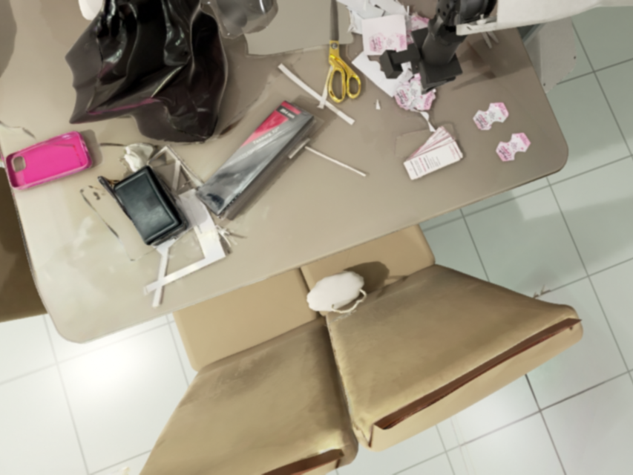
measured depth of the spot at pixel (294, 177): 0.719 meters
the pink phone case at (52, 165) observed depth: 0.723 meters
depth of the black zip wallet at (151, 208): 0.679 meters
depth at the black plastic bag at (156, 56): 0.607 meters
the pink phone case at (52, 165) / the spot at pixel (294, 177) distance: 0.496 meters
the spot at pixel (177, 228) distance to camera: 0.676 meters
